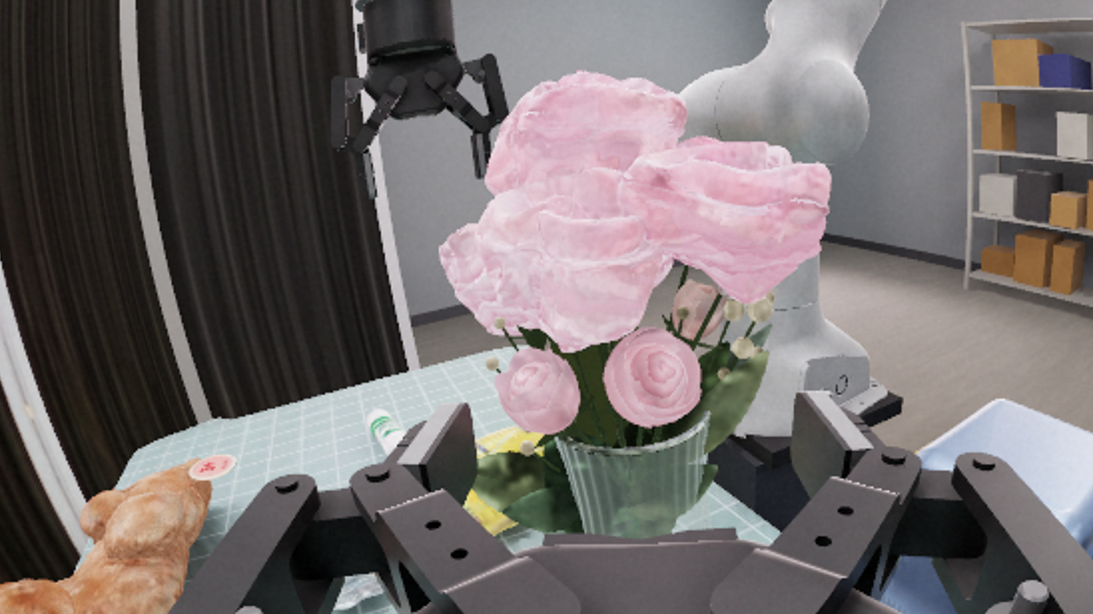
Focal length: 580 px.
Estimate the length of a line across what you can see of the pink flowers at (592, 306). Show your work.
True size ≈ 13.2 cm
Edges: (448, 237), (759, 386)
Size in pixels = √((759 − 448)² + (386 − 237)²) = 345 px
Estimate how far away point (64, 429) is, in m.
0.667
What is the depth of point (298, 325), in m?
1.390
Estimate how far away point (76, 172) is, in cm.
74.1
